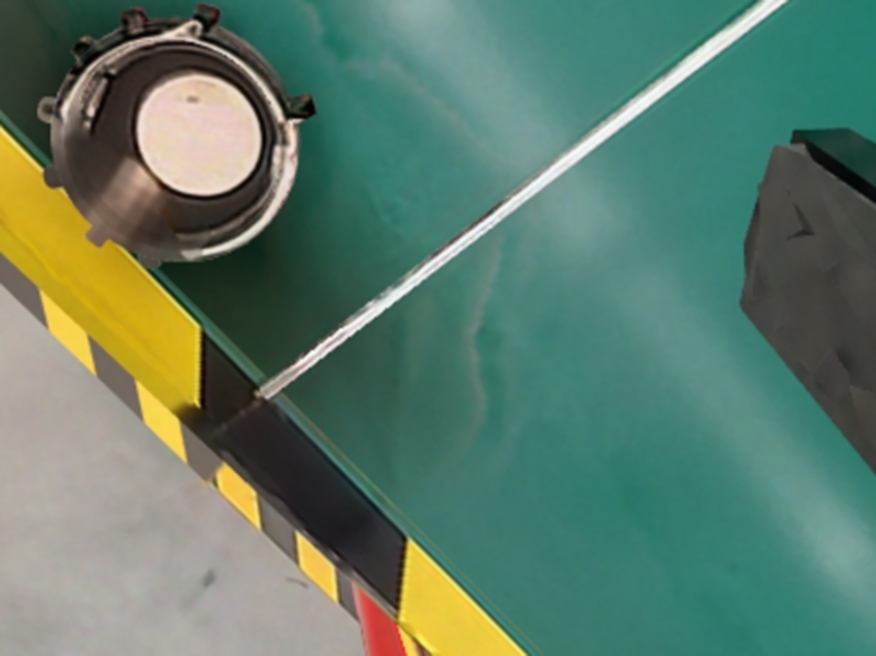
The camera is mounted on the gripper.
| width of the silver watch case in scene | 4.9 centimetres. |
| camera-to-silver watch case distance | 17.0 centimetres. |
